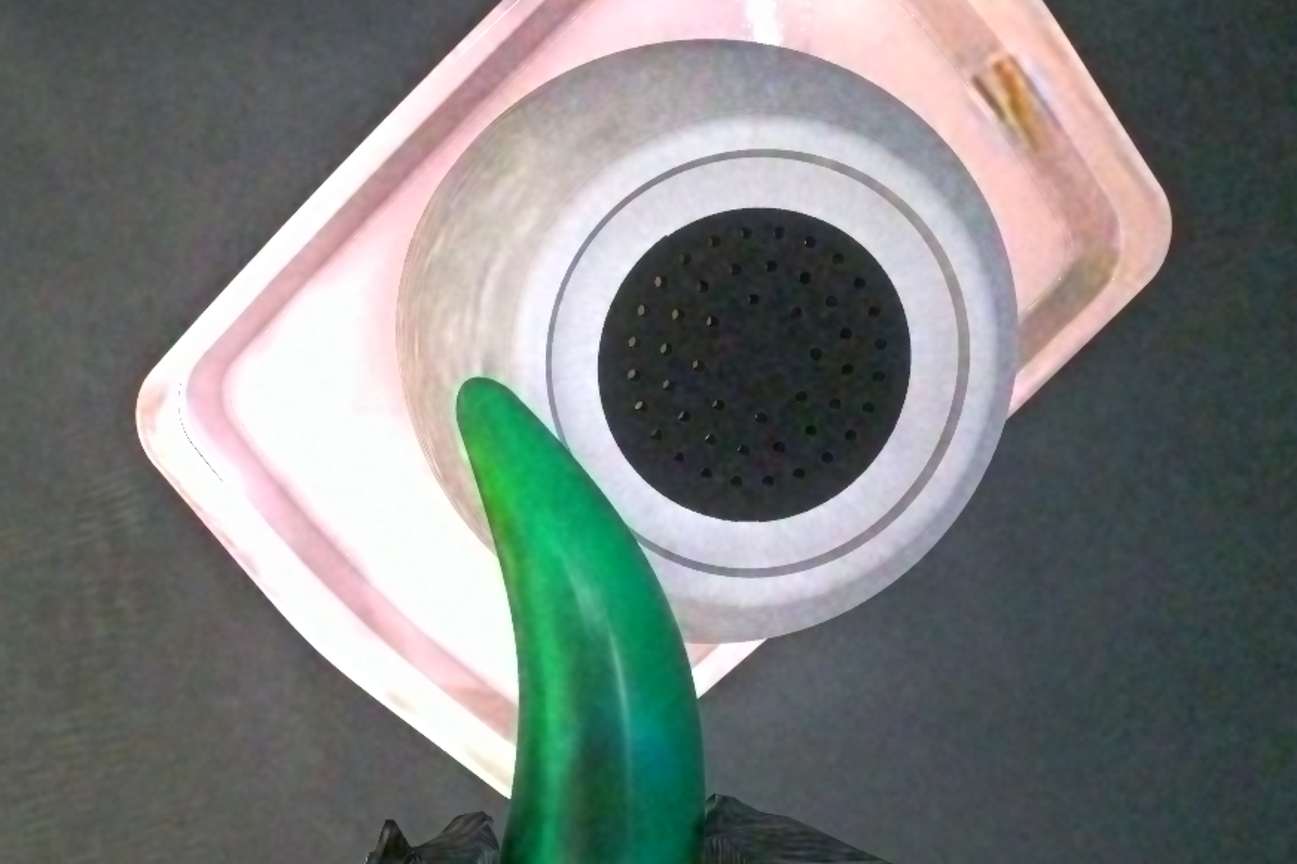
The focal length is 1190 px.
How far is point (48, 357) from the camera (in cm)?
28.7
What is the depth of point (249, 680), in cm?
30.5
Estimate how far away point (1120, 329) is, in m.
0.297
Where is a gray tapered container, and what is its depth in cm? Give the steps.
Pixel: (821, 528)
Endpoints: (428, 202), (992, 457)
Size in the image = √((992 − 428)² + (457 − 202)²) = 619 px
Physical size ≈ 10.3 cm
Depth = focal length × physical size ÷ size in the image = 1190 × 10.3 ÷ 619 = 19.8 cm
